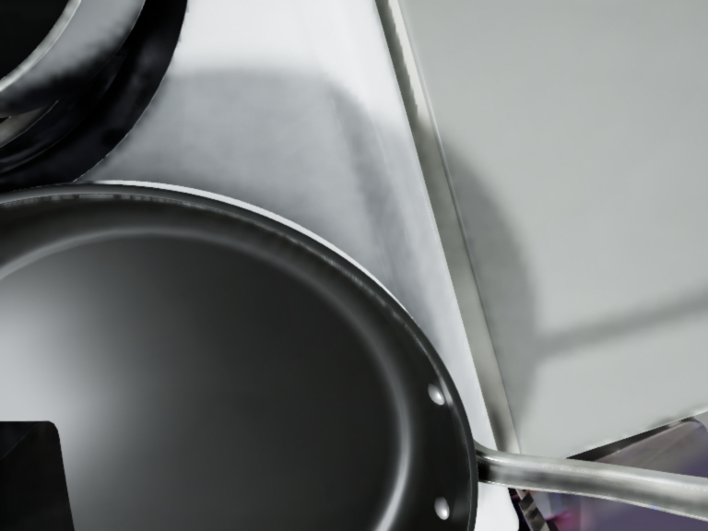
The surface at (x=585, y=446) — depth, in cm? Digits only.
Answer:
29.7
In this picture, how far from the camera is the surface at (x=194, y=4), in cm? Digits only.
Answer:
21.7
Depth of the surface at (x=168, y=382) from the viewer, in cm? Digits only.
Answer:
24.7
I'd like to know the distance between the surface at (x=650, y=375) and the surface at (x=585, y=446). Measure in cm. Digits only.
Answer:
5.1
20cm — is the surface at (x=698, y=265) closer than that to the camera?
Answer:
no
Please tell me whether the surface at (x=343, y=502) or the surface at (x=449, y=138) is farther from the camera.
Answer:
surface at (x=343, y=502)
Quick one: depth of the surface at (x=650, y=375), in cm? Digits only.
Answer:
28.8
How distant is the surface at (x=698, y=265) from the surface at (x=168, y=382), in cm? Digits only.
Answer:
25.9
